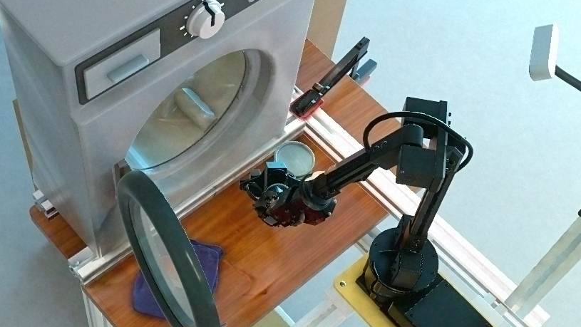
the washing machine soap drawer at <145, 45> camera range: 936 millimetres
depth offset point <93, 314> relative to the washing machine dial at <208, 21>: 671 millimetres
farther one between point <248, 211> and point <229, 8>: point <248, 211>
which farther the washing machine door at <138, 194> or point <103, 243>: point <103, 243>
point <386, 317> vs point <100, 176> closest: point <100, 176>
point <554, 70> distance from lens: 1087 millimetres
